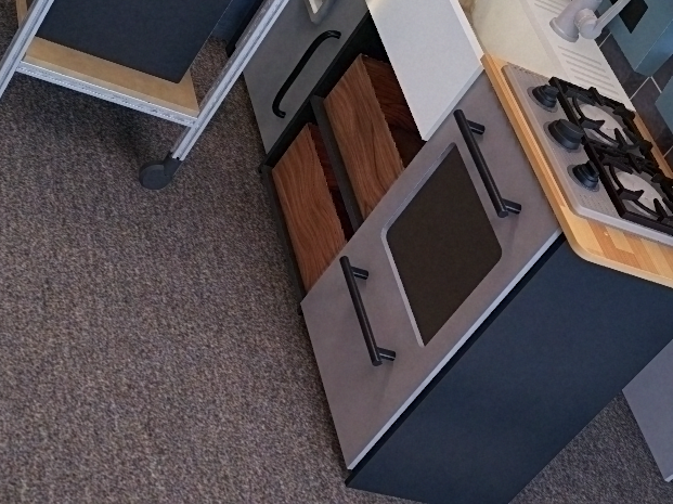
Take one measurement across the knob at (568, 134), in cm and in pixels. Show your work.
Real size: about 4.6 cm
Opposite edges: (550, 122), (580, 142)
Size in pixels = sqrt((580 - 550)^2 + (142 - 122)^2) = 36 px
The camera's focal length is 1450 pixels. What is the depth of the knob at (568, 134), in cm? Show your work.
Distance = focal length * real size / size in pixels = 1450 * 4.6 / 36 = 185.3 cm
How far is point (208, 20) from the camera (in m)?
2.157
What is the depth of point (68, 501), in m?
1.749
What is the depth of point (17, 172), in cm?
216.1
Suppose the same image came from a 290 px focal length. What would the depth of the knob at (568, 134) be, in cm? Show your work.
Distance = focal length * real size / size in pixels = 290 * 4.6 / 36 = 37.1 cm
